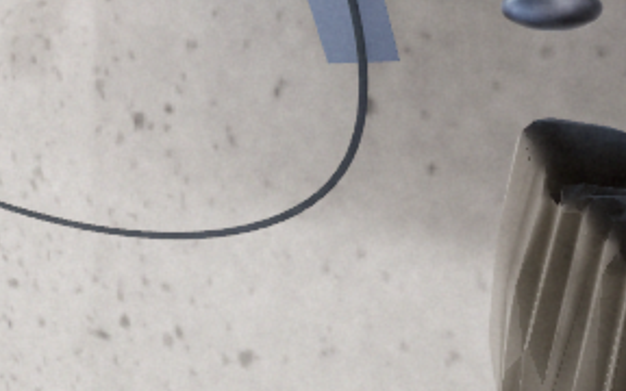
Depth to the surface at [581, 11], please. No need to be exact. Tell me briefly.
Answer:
About 32 cm from the camera.
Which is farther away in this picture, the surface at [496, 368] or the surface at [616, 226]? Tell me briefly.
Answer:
Looks like the surface at [496, 368].
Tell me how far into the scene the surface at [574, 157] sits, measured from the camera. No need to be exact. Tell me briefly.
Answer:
9 cm from the camera.
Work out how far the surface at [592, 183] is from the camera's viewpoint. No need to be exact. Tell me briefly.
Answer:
Roughly 9 cm.
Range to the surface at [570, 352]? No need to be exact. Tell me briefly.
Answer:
Maybe 8 cm.
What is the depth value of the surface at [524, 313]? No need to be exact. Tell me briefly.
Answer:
Approximately 10 cm.
